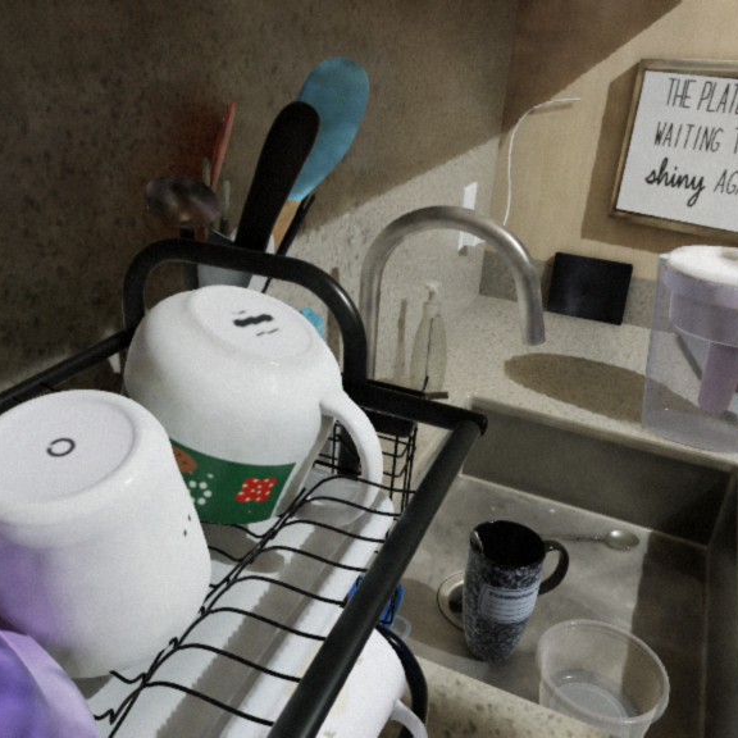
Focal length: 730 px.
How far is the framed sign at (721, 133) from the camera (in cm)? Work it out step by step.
Physical size ≈ 28.7 cm
Edges: (701, 235), (736, 60)
Apparent size = √((736 - 701)² + (235 - 60)²) = 178 px
Depth = focal length × physical size / apparent size = 730 × 28.7 / 178 = 117.7 cm
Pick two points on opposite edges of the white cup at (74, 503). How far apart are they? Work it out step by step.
Physical size ≈ 11.6 cm
Edges: (39, 397), (129, 668)
Apparent size = √((129 - 39)² + (668 - 397)²) = 286 px
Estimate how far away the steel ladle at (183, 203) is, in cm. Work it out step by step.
Physical size ≈ 4.4 cm
Edges: (154, 179), (209, 224)
Apparent size = √((209 - 154)² + (224 - 179)²) = 71 px
Depth = focal length × physical size / apparent size = 730 × 4.4 / 71 = 45.2 cm
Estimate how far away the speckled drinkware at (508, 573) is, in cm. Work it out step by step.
Physical size ≈ 16.4 cm
Edges: (472, 650), (530, 529)
Apparent size = √((530 - 472)² + (650 - 529)²) = 134 px
Depth = focal length × physical size / apparent size = 730 × 16.4 / 134 = 89.3 cm
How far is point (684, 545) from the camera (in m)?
1.07
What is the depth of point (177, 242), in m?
0.45
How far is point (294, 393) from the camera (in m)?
0.35
